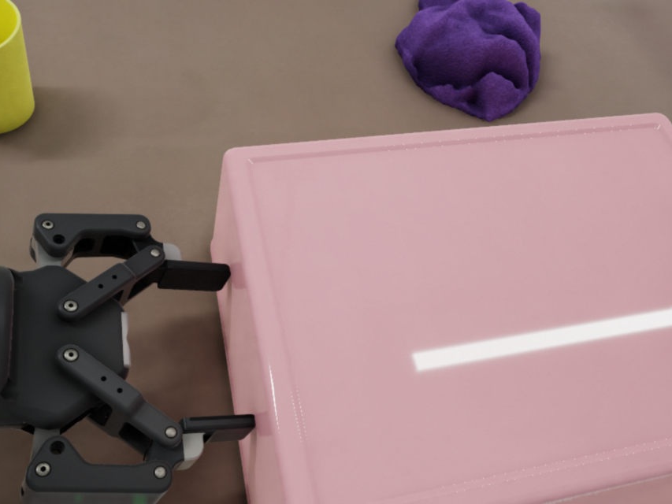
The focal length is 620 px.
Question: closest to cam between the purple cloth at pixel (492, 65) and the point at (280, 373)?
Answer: the point at (280, 373)

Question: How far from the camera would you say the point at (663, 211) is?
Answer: 37.5 cm

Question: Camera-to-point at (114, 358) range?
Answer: 29.5 cm

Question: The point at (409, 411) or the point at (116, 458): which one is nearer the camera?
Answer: the point at (409, 411)

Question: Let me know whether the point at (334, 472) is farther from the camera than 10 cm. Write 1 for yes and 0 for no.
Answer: 1

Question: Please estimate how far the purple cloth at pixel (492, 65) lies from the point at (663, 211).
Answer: 22.0 cm

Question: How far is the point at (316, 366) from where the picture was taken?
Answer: 29.0 cm

